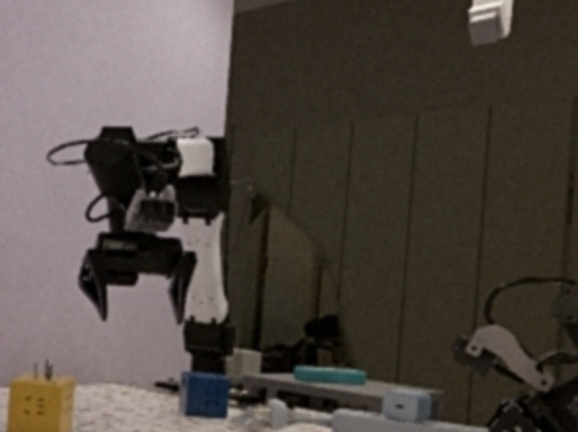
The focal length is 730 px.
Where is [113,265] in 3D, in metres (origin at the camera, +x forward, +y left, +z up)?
(0.839, 0.206, -0.058)

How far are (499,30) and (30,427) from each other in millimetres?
983

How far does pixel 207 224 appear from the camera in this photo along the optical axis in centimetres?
119.3

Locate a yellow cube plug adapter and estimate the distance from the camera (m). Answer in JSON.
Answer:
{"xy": [36, 405], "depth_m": 0.734}

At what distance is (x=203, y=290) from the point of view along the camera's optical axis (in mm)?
1239

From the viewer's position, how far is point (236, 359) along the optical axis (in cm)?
240.3

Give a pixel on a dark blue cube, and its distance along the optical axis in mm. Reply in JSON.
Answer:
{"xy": [195, 386], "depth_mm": 1020}

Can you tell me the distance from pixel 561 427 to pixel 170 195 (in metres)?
0.44

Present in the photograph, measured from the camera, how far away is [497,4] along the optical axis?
1.30 meters

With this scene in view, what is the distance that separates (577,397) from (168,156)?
529 millimetres

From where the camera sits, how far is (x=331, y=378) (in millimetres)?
1635

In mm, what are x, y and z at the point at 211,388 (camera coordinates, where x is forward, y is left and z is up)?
(1027, 112, -246)

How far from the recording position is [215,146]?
1.16 metres

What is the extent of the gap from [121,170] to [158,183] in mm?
101

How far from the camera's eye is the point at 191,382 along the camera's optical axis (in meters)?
1.02

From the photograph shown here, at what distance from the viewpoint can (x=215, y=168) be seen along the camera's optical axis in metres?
1.21
